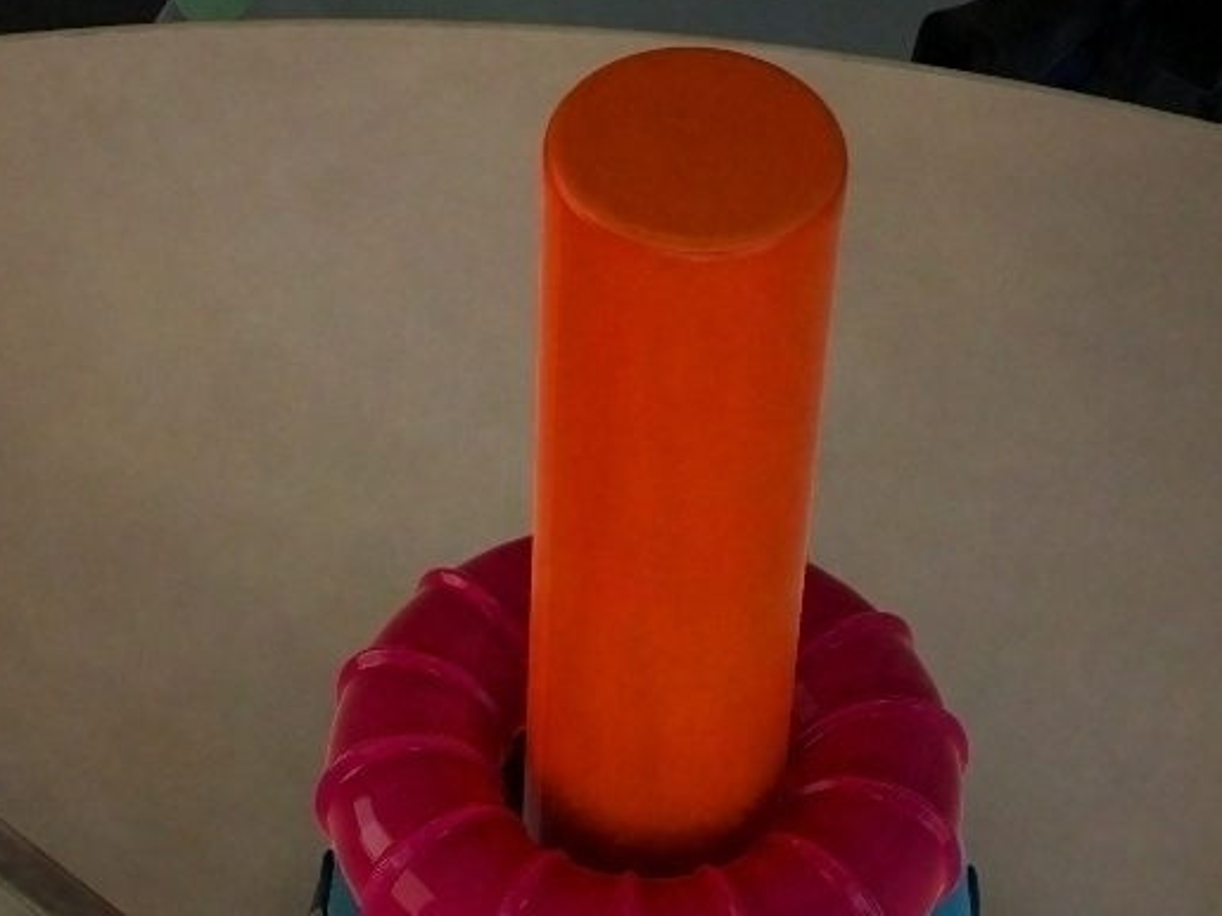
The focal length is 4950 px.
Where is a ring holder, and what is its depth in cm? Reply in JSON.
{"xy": [660, 523], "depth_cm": 65.8}
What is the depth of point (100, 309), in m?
0.886
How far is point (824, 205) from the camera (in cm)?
62.7
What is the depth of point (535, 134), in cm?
92.1
